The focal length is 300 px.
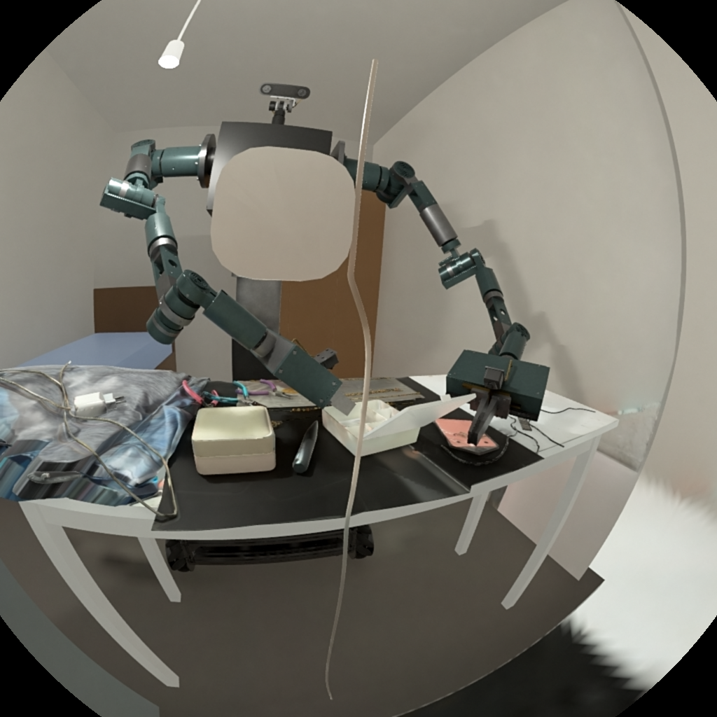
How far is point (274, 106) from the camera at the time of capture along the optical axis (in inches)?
26.20

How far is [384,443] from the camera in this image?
0.404 meters

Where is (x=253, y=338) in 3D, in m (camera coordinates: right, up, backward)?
(-0.133, 0.025, -0.367)

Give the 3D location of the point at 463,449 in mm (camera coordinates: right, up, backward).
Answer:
(154, -134, -417)

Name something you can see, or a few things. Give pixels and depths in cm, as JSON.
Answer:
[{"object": "white compartment box", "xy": [379, 431], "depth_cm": 35.1}, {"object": "beige cord", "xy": [167, 469], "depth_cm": 27.8}, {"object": "white plug charger", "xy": [98, 400], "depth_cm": 30.2}, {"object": "cream jewellery case", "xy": [239, 430], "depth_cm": 32.8}]

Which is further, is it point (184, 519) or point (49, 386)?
point (49, 386)

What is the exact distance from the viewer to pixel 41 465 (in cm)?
17.9

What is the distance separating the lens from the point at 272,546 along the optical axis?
837 millimetres

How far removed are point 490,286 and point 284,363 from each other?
1.780 ft

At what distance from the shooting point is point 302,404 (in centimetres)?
54.8

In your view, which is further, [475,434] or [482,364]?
[482,364]

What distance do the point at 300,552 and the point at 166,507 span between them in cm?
72.0

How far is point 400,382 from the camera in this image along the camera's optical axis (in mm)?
731

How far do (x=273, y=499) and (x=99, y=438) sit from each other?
0.218 m

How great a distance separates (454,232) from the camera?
0.785 metres

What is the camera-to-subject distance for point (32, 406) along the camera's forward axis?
8.90 inches

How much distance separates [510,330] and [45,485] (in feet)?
2.449

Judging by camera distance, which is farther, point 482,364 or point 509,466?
point 482,364
